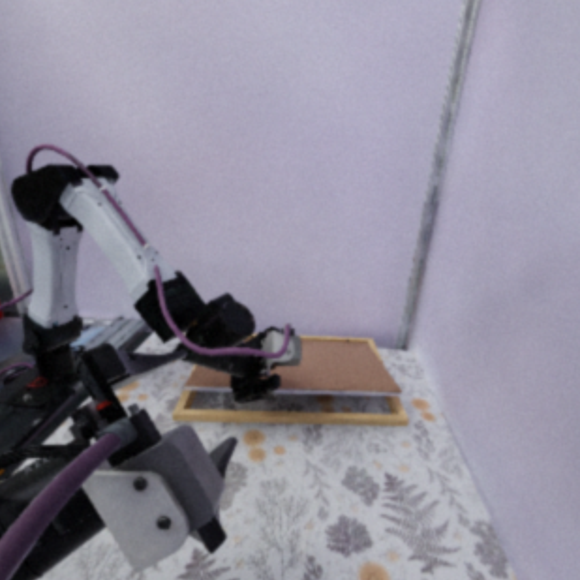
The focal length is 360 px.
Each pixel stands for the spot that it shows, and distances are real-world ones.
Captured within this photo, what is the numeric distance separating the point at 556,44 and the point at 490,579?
684mm

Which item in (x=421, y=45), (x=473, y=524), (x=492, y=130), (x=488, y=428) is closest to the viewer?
(x=473, y=524)

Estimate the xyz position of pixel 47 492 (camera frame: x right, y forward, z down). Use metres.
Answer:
(-0.074, 0.111, 0.064)

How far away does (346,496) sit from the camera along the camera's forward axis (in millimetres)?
510

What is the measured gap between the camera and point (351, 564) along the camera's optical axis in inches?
16.38

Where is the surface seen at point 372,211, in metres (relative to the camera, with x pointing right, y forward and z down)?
(0.213, 0.911, -0.187)

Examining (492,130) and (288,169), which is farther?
(288,169)

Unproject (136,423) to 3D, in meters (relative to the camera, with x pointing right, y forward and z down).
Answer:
(-0.067, 0.160, 0.060)

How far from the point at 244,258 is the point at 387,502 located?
670mm

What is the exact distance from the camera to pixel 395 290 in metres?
0.970

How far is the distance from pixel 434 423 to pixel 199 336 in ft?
1.575

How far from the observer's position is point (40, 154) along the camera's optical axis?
94.2 centimetres

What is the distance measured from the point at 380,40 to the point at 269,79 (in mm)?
245

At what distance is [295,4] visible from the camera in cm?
79.9

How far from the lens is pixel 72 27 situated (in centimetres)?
85.1

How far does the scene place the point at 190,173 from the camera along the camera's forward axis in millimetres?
923

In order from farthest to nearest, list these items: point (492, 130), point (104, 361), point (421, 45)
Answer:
point (421, 45) → point (492, 130) → point (104, 361)

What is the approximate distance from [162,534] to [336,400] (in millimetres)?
614

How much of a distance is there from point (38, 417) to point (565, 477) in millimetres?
802

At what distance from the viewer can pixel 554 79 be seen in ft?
1.554

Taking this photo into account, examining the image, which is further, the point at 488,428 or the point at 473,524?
the point at 488,428

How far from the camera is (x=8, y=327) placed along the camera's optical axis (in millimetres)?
972
